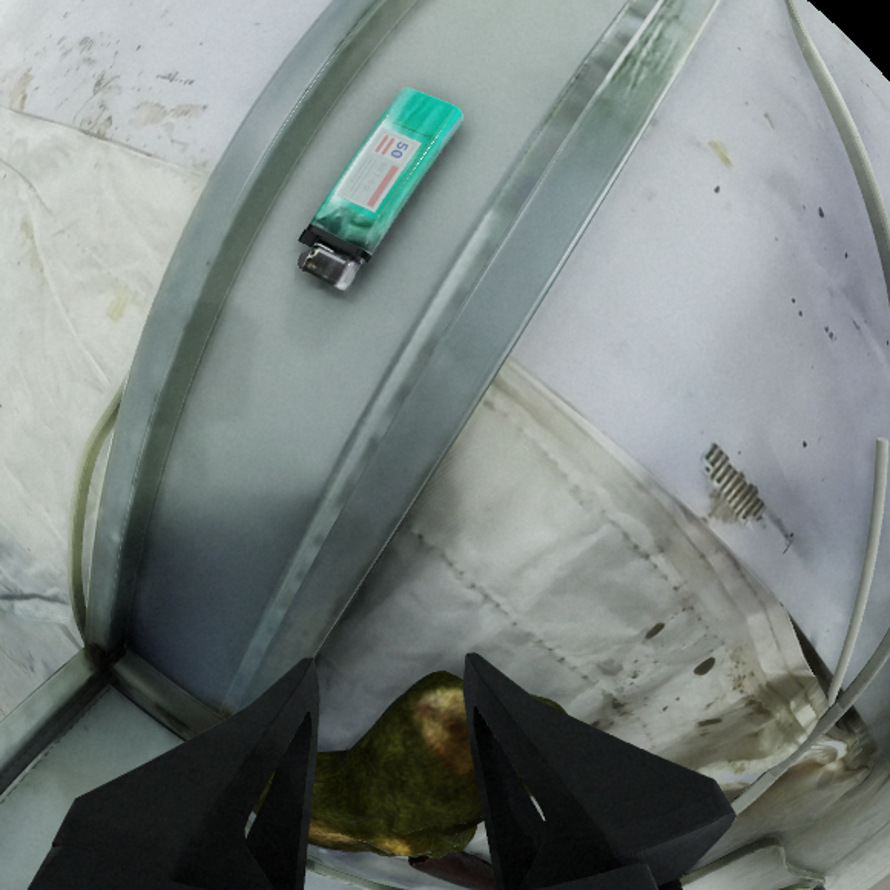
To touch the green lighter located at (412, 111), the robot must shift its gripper 0.9 cm right, 17.0 cm up and 5.5 cm forward.
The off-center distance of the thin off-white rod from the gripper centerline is 23.6 cm right.
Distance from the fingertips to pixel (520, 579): 8.0 cm.
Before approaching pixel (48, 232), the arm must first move 19.4 cm left and 17.1 cm up.
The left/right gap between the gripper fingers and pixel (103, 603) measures 15.8 cm left.
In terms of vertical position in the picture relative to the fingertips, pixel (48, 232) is further up.
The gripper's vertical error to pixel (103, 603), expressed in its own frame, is 4.0 cm down.
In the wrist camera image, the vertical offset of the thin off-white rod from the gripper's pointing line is 0.4 cm up.
